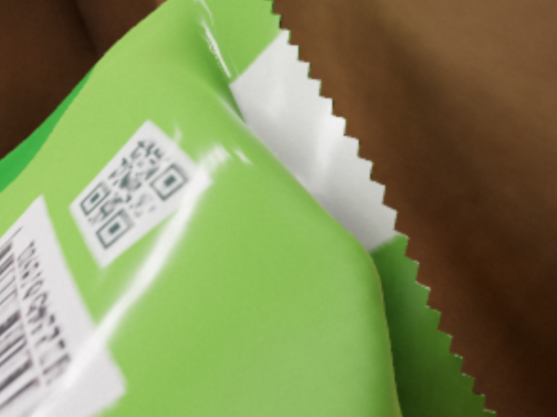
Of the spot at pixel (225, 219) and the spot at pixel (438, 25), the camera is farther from the spot at pixel (438, 25).
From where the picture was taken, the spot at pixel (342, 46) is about 0.11 m away.
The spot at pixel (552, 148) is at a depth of 0.09 m.
